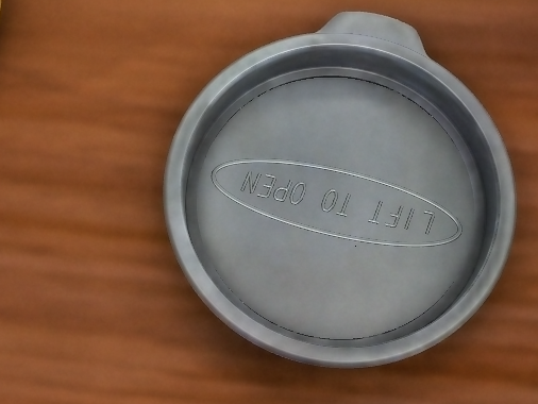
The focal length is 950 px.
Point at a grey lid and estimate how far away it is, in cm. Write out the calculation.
Pixel: (399, 245)
Edge pixels: (235, 60), (444, 338)
Apparent size = sqrt((444 - 235)^2 + (338 - 60)^2) = 348 px
True size ≈ 6.6 cm
Distance from the camera = focal length * true size / apparent size = 950 * 6.6 / 348 = 18.0 cm
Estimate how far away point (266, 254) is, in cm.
18.1
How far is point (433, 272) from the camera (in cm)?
18.0
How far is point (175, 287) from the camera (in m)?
0.181
